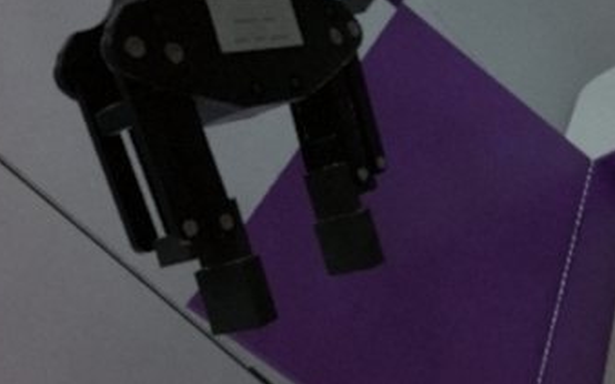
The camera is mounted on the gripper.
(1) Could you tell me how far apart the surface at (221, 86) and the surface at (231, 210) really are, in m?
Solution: 0.030 m.
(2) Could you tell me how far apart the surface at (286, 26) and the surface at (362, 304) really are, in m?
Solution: 0.130 m.
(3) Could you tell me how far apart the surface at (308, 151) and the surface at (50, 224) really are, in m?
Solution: 0.256 m.
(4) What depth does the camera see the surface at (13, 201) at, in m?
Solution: 0.439 m.
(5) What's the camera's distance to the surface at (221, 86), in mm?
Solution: 187 mm.
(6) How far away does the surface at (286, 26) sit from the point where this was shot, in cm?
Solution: 20.9 cm.
